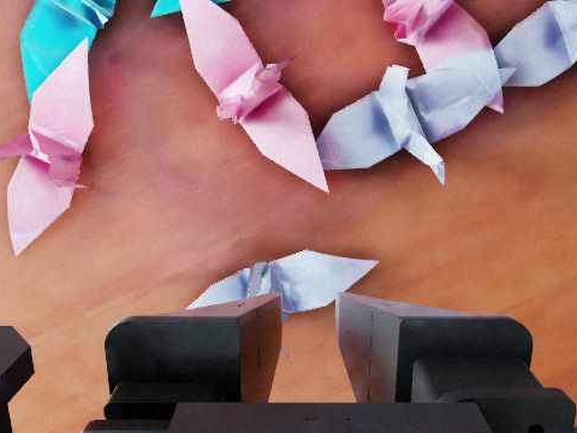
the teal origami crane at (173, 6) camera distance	246 mm
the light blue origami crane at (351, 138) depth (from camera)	267 mm
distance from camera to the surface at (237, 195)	292 mm
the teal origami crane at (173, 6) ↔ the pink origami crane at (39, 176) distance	120 mm
